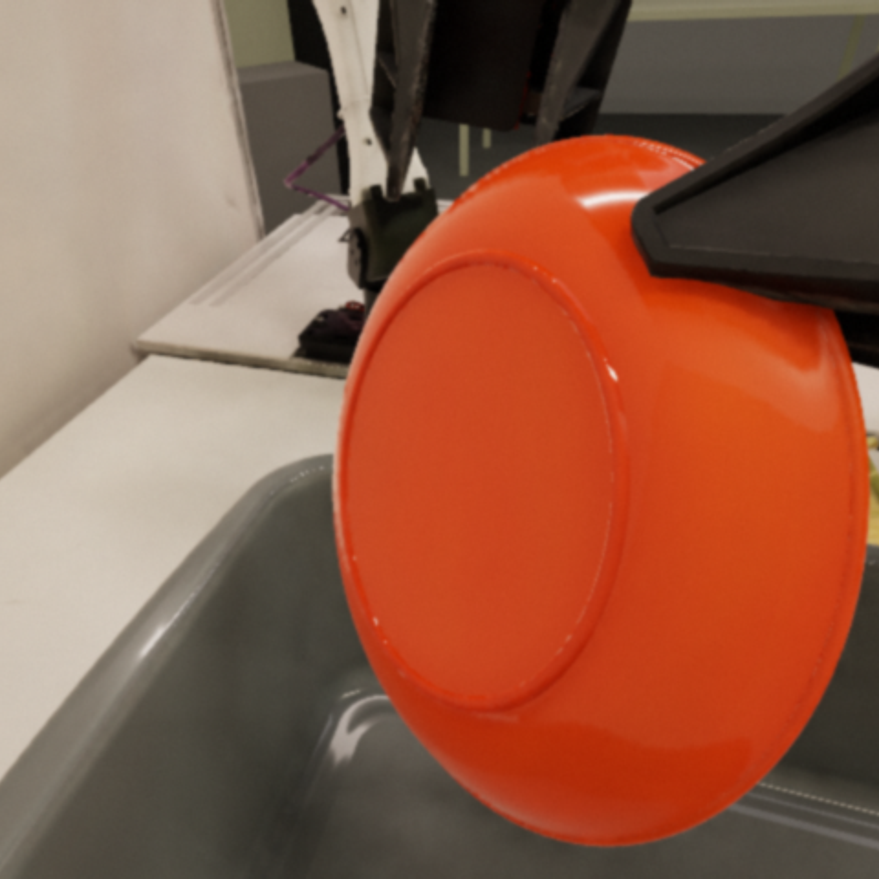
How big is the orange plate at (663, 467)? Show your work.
Real size ~ 13.5 cm
Edge pixels: (601, 135), (601, 845)
Apparent size = 845 - 135 = 710 px
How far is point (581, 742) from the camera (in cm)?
11.8
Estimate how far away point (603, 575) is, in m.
0.11
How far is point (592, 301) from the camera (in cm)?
11.8
